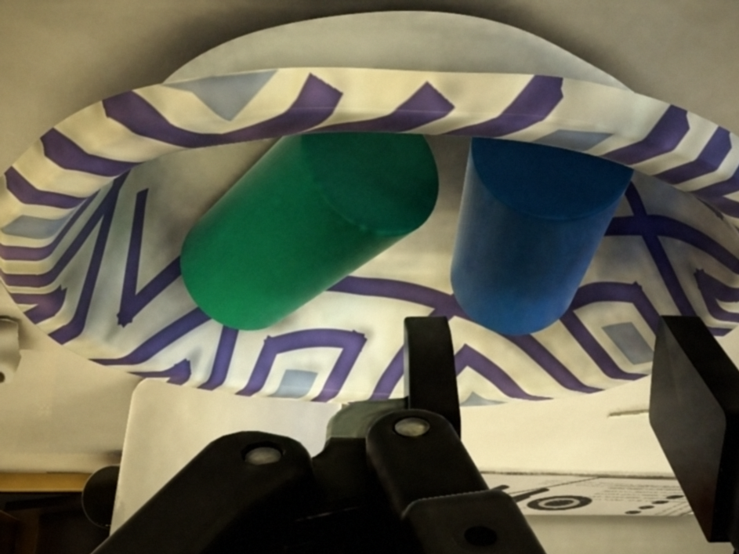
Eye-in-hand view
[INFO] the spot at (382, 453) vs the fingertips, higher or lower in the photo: lower
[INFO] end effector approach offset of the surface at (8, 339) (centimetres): 12
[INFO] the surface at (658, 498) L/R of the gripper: right
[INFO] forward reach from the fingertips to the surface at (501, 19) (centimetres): 2
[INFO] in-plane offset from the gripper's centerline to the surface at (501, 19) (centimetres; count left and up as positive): [1, 6]
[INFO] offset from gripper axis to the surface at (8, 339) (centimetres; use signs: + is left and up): [15, -5]
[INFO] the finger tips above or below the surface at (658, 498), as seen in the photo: above
